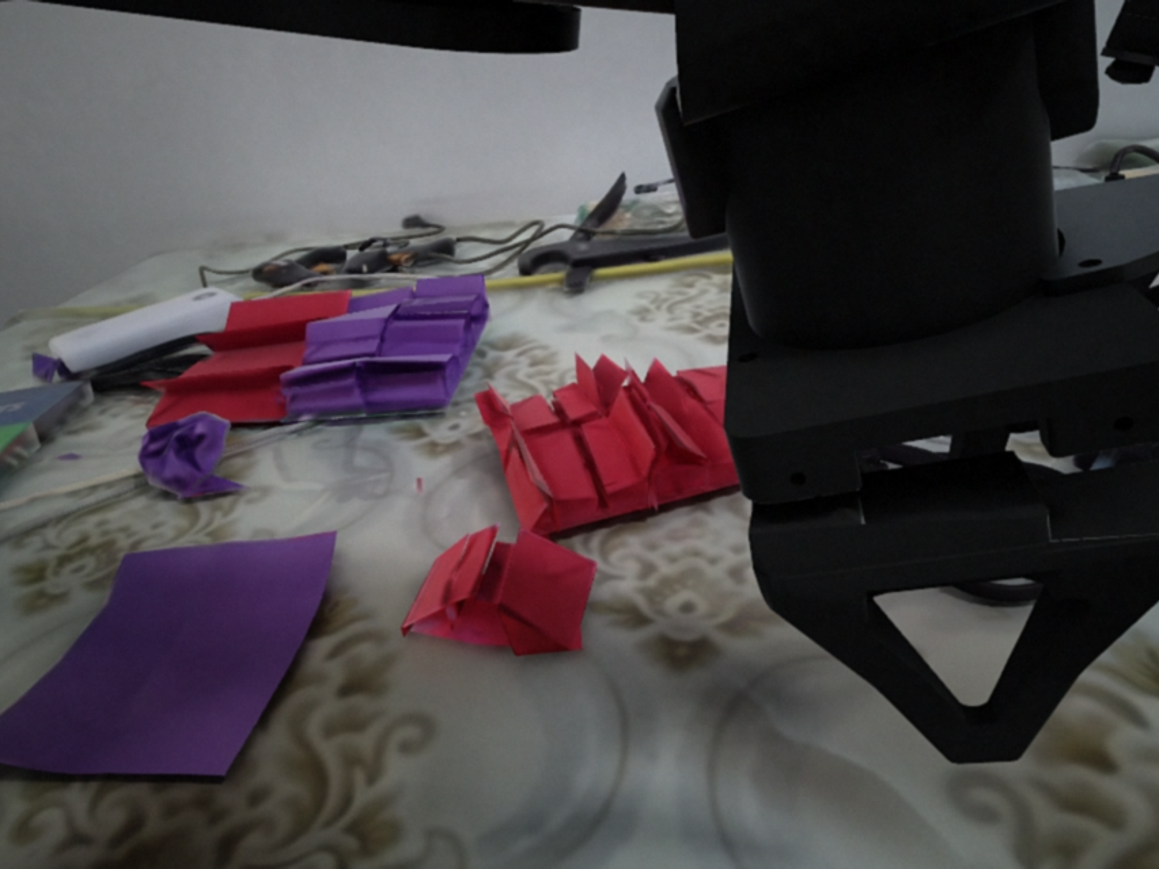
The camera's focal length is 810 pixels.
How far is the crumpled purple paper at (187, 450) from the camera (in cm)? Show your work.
Real span ≈ 4.8 cm
Opposite edges: (178, 420), (200, 495)
Apparent span = sqrt((200 - 178)^2 + (495 - 420)^2) = 78 px
Depth = focal length * real span / apparent span = 810 * 4.8 / 78 = 49.8 cm
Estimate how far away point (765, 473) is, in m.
0.13
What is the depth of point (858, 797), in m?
0.25
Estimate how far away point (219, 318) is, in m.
0.72
